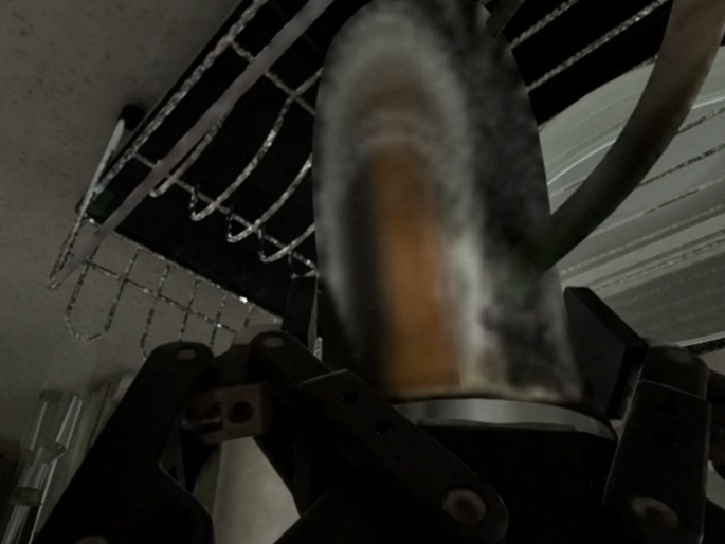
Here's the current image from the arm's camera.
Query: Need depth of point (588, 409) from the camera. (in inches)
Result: approx. 4.2 in
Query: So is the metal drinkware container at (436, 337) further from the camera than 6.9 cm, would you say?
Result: yes
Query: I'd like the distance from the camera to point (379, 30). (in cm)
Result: approx. 17.9 cm
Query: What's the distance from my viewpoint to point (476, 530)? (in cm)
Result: approx. 6.6 cm
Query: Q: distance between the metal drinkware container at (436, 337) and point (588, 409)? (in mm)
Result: approx. 33 mm
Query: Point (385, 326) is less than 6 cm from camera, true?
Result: no
